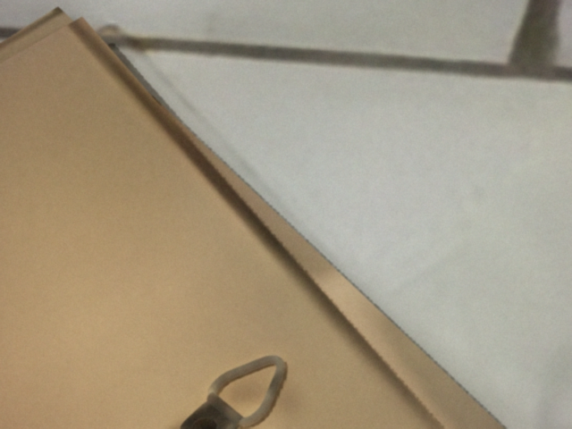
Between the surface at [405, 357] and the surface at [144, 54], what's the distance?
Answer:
~6.2 inches
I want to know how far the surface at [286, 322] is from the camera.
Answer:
~13.5 inches
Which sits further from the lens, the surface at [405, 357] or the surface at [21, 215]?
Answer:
the surface at [21, 215]
